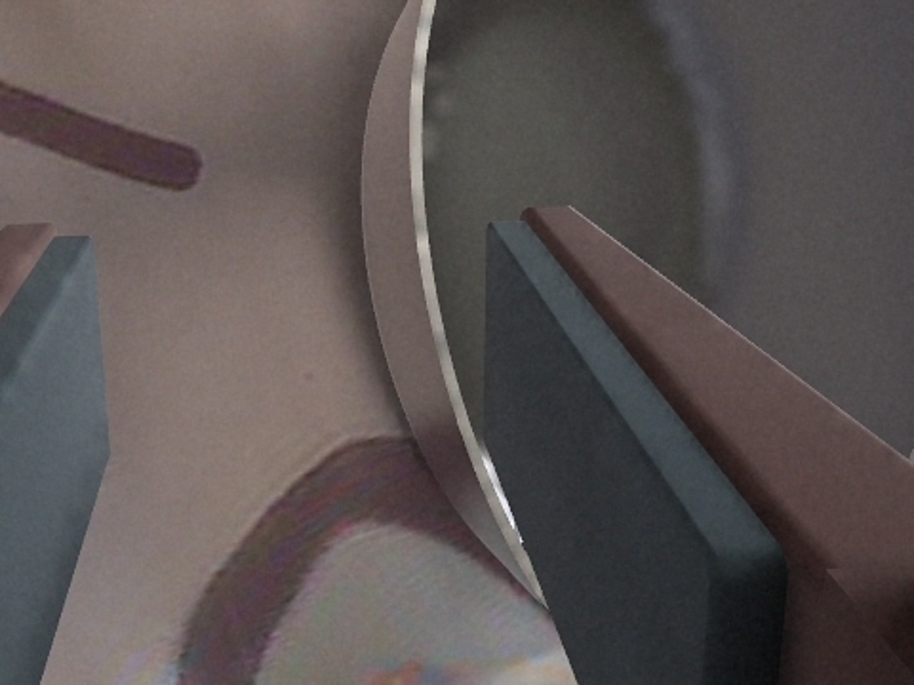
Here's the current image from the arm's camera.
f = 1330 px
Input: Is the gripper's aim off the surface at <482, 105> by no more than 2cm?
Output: No
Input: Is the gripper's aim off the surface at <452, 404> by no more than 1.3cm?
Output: No
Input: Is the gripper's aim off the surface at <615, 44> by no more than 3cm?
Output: No
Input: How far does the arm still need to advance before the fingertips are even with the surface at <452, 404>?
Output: 3.8cm
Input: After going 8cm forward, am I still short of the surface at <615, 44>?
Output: Yes
